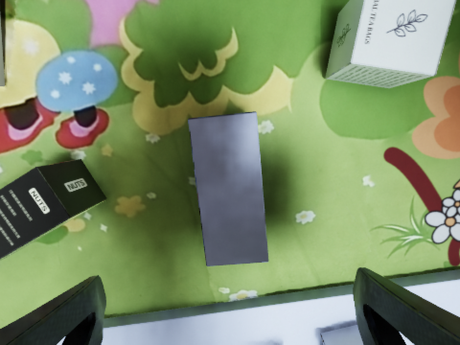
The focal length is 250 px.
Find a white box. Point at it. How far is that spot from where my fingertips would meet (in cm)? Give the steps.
Where the fingertips would meet: at (228, 287), depth ≈ 9.5 cm
White box: at (233, 227), depth ≈ 13.8 cm
Ahead = object depth − fingertip depth = 13.8 − 9.5 = 4.3 cm
Right of the fingertips ≈ 0.2 cm
Down from the fingertips ≈ -1.3 cm
Distance = √(ahead² + right² + down²) = √(4.3² + 0.2² + (-1.3)²) = 4.5 cm
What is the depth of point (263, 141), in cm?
17.0
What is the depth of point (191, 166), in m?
0.174
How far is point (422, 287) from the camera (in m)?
0.170
